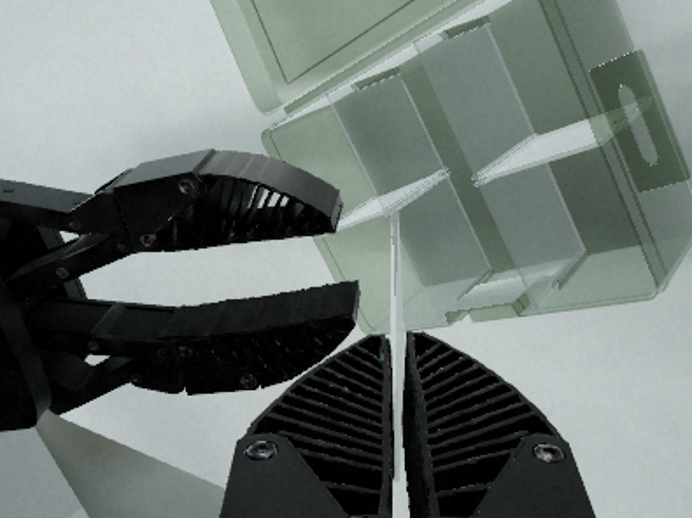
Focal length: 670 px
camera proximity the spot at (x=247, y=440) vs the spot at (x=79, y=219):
spot at (x=247, y=440)
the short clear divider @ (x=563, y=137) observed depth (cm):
24
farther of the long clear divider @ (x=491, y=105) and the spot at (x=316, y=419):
long clear divider @ (x=491, y=105)
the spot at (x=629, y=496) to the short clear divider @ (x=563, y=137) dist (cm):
20
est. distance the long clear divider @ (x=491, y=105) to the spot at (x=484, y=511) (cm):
19
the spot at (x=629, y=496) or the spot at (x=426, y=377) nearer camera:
spot at (x=426, y=377)
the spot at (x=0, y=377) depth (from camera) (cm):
24
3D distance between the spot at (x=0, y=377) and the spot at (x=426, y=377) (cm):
18
